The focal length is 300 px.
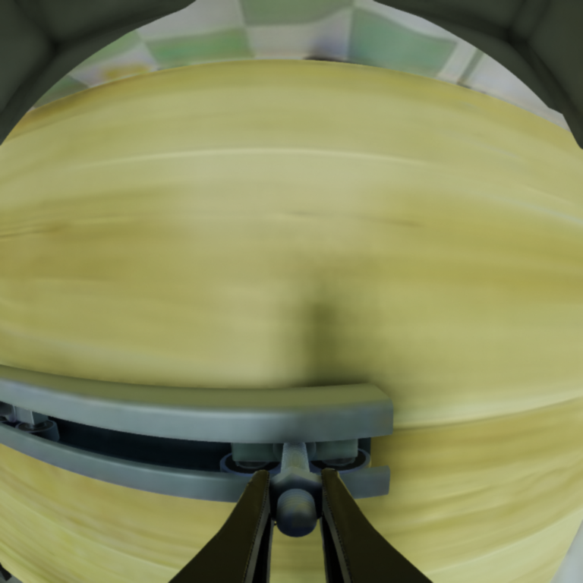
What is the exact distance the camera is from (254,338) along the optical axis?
6.64 inches

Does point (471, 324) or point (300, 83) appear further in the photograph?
point (300, 83)

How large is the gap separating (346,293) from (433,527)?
19.0cm

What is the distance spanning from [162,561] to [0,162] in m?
0.42

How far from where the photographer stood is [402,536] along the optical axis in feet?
0.50

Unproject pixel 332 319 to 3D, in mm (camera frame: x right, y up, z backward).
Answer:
(24, -16, -170)

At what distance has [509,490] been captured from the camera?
153mm

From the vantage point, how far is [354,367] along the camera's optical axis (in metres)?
0.17

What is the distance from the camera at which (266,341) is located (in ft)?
0.55

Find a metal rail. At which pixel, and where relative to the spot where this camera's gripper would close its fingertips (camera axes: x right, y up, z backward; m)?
(113, 439), offset (-0.124, -0.039, -0.075)

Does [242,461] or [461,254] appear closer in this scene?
[242,461]

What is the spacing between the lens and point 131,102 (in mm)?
190

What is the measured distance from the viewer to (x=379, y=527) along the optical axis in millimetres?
153

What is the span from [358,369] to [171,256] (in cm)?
13.4

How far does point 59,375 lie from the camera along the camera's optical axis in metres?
0.16

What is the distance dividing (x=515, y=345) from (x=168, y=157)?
0.927ft

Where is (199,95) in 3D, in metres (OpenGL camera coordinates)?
(-0.072, 0.154, -0.188)
